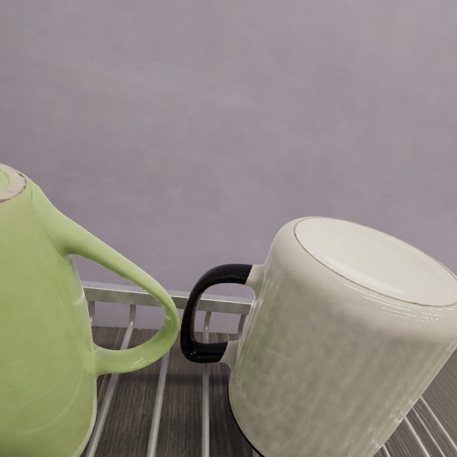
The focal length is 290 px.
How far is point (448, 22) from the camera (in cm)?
22.4
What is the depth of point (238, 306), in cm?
19.0
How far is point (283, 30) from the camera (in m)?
0.205
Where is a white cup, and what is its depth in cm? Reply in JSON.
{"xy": [400, 315], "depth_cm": 8.9}
